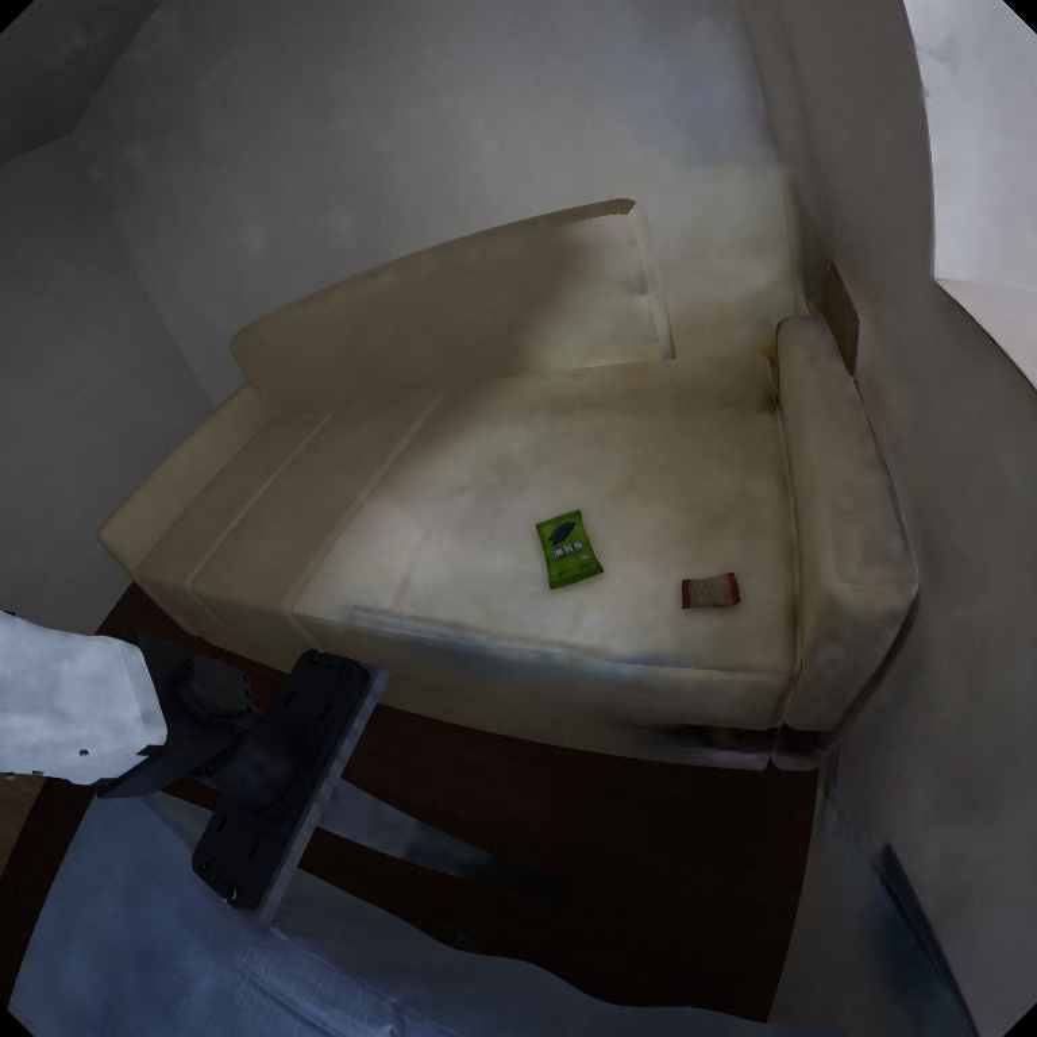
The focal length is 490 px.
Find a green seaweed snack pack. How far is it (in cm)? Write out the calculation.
Pixel: (566, 544)
Edge pixels: (545, 557), (589, 541)
Apparent span = √((589 - 545)² + (557 - 541)²) = 47 px
Real span ≈ 7.1 cm
Distance = focal length × real span / apparent span = 490 × 7.1 / 47 = 74.0 cm
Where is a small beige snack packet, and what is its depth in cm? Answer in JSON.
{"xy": [714, 597], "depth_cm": 58.3}
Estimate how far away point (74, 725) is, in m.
0.114
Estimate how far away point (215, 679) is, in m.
0.207
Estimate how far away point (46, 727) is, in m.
0.101
